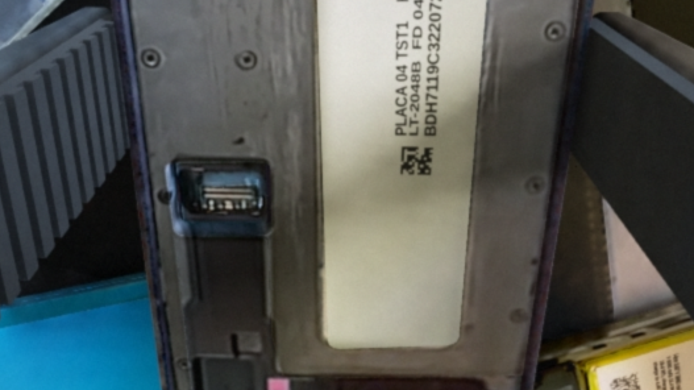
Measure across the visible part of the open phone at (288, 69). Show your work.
Actual size: about 7.0 cm
Edge pixels: (120, 69), (583, 69)
Apparent size = 583 - 120 = 463 px
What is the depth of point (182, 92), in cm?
9.8
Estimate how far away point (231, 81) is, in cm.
9.7
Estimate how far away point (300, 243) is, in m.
0.11
